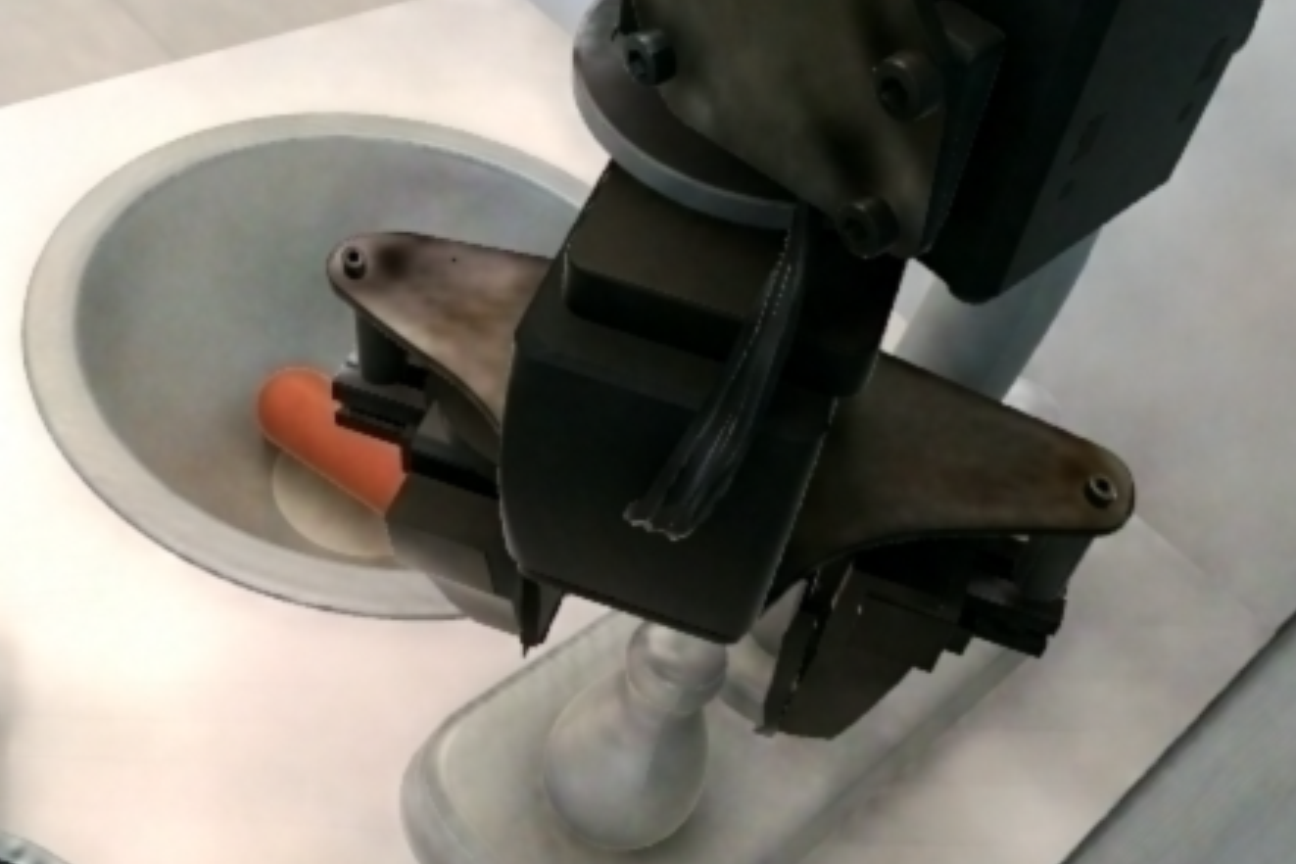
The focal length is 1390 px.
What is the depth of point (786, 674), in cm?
19.0
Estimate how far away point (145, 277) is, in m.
0.34
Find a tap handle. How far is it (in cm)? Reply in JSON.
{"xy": [606, 736], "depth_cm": 22.5}
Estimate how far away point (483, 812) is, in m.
0.24
